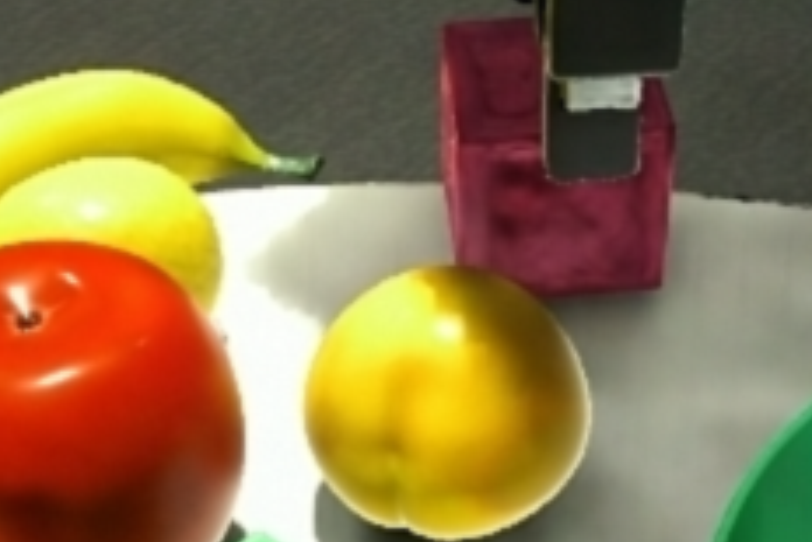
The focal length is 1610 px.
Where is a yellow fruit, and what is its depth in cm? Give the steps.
Location: (407, 368)
Endpoints: (346, 505), (544, 307)
Size in the image = √((544 − 346)² + (505 − 307)²) = 280 px
Physical size ≈ 5.8 cm
Depth = focal length × physical size / size in the image = 1610 × 5.8 / 280 = 33.4 cm
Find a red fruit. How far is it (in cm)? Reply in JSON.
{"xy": [19, 428], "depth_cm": 28.5}
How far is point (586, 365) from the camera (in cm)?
39.8
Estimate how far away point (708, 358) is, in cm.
40.1
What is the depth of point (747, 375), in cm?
39.6
